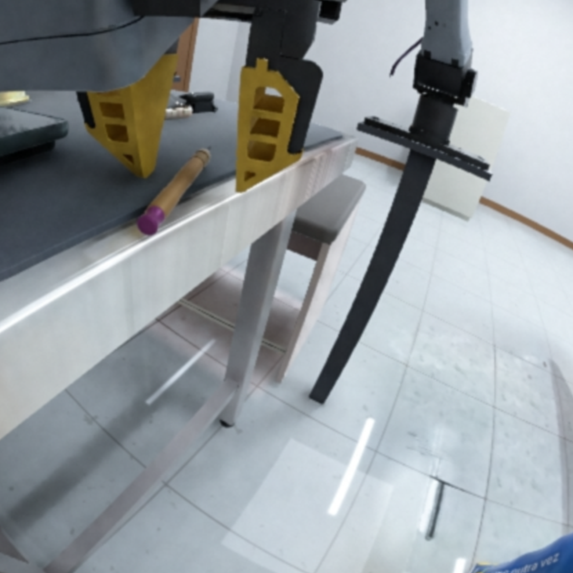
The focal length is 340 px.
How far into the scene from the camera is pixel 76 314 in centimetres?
9.0

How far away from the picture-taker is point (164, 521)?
19.29 inches

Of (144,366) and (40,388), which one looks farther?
(144,366)

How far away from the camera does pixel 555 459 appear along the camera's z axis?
2.389 feet

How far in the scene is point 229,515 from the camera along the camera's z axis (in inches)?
21.00

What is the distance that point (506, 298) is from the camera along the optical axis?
4.713ft

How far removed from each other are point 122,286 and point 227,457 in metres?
0.632

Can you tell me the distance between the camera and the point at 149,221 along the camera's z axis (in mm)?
106

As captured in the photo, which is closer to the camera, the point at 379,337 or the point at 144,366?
the point at 144,366

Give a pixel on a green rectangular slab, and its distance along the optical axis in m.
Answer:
[10,127], 0.122 m

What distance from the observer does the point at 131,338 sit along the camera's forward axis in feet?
2.640

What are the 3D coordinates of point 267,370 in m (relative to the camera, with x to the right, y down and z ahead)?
(-0.046, 0.211, 0.842)

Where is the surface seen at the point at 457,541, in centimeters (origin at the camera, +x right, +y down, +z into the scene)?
(37.7, 55.7, 53.9)

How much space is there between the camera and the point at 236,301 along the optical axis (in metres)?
1.025

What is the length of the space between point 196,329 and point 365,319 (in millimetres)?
470

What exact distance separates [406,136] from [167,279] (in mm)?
431

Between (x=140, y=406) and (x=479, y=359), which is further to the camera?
(x=479, y=359)

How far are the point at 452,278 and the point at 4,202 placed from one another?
5.347ft
